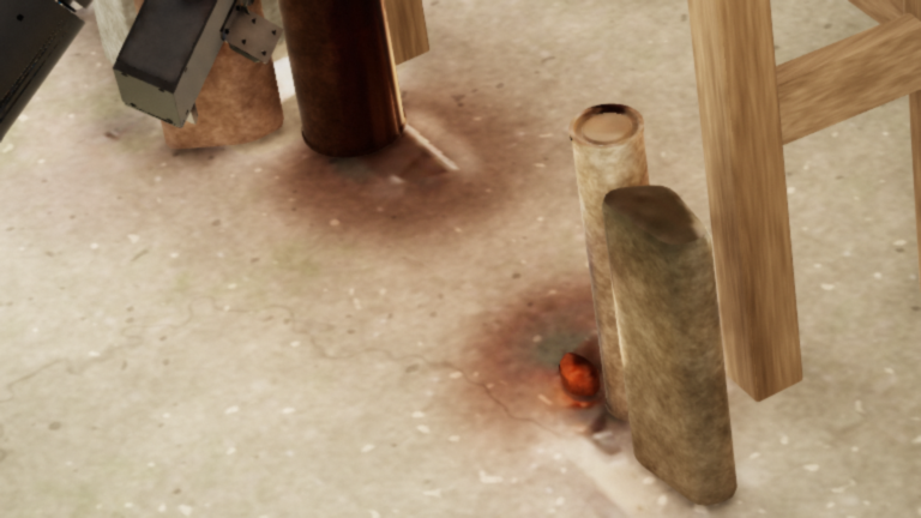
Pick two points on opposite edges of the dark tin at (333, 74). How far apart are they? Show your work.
Actual size: about 9.6 cm
Edge pixels: (294, 82), (395, 64)
Size in the image = sqrt((395 - 294)^2 + (82 - 64)^2) = 103 px
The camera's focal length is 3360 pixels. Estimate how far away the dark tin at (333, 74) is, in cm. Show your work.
Distance from the camera = focal length * actual size / size in the image = 3360 * 9.6 / 103 = 313.2 cm
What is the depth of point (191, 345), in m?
2.952
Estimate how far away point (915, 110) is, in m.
2.751
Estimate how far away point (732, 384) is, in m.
2.818
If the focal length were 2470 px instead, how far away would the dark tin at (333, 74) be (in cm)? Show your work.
Distance from the camera = focal length * actual size / size in the image = 2470 * 9.6 / 103 = 230.2 cm
